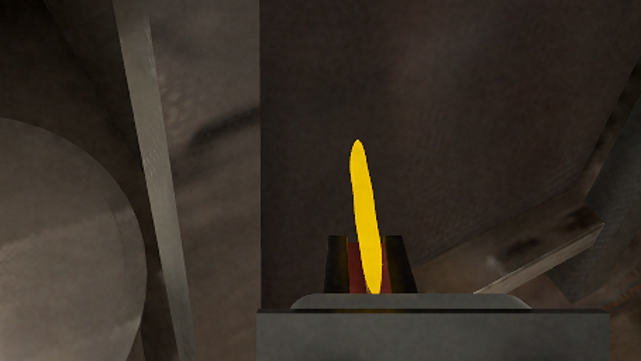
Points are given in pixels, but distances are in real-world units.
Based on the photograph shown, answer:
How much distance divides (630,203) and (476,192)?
0.141 metres

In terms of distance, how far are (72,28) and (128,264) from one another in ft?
1.085

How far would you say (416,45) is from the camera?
430mm

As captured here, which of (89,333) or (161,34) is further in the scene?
(89,333)

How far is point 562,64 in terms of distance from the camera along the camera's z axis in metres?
0.533

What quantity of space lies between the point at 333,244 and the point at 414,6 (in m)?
0.271

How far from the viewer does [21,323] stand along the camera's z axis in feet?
1.387

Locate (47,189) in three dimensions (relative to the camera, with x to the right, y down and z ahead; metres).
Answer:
(-0.158, 0.005, 0.480)

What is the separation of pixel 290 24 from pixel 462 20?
4.45 inches

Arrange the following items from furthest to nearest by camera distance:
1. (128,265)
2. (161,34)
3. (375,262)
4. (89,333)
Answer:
(128,265), (89,333), (161,34), (375,262)

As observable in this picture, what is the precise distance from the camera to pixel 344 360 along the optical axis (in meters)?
0.064

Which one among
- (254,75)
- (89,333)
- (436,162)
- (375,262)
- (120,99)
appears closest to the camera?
(375,262)

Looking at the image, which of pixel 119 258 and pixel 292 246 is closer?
pixel 119 258

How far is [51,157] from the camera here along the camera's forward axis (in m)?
0.504

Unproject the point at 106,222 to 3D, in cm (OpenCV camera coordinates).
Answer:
(-12.3, 2.4, 47.8)

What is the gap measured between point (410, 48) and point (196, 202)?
6.07 inches

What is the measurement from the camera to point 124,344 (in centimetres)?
43.7

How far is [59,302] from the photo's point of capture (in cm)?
43.6

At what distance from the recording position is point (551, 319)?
63mm

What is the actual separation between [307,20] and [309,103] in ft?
0.187

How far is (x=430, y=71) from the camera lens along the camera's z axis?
455mm

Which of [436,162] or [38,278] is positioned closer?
[38,278]

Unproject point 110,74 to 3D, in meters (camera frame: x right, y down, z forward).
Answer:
(-0.163, -0.083, 0.645)
